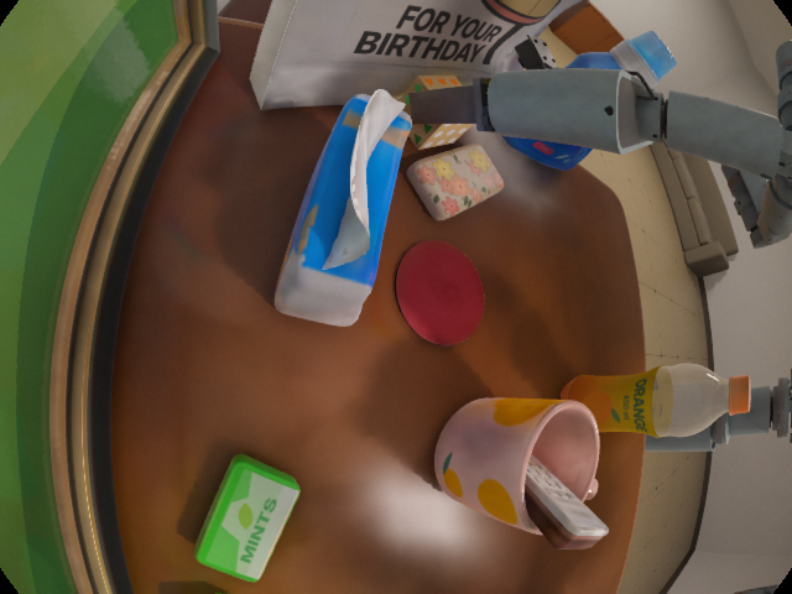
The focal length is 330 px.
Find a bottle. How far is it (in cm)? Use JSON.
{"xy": [692, 396], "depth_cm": 18.3}
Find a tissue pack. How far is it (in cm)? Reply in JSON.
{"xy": [335, 279], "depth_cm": 15.6}
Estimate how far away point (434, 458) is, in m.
0.238
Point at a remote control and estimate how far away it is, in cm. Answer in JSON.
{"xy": [553, 504], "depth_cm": 15.2}
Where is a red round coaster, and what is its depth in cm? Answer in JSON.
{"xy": [423, 288], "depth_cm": 27.0}
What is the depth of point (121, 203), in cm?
14.9
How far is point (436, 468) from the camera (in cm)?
23.4
